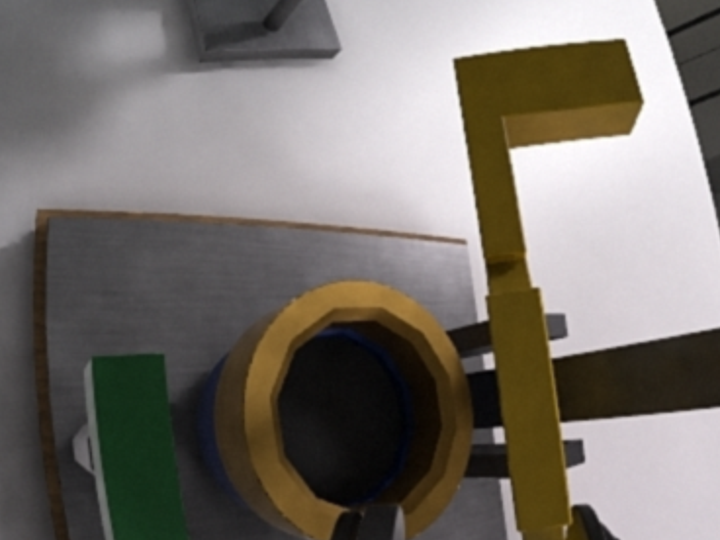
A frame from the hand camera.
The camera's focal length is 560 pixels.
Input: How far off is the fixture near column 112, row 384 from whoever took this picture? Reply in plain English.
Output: The camera is separated from the fixture near column 112, row 384 by 3 inches.
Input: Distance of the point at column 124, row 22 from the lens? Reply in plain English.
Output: In camera coordinates, the point at column 124, row 22 has a depth of 8 inches.
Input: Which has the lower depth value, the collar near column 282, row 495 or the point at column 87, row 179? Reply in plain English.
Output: Comparing the collar near column 282, row 495 and the point at column 87, row 179, the smaller distance from the camera belongs to the collar near column 282, row 495.
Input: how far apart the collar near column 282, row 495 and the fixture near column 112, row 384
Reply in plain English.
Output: distance from the collar near column 282, row 495 to the fixture near column 112, row 384 is roughly 2 inches
